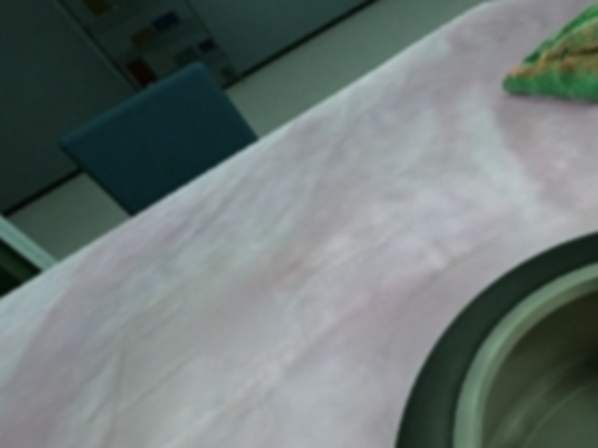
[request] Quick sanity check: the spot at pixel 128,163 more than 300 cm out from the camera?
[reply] no
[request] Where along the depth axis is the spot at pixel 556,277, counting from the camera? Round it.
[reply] 8 cm
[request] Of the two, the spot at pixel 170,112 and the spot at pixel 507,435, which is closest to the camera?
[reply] the spot at pixel 507,435
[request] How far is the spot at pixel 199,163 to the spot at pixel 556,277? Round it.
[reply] 137 cm
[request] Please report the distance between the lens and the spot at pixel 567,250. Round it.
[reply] 8 cm
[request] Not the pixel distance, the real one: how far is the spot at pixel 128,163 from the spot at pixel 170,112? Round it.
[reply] 17 cm
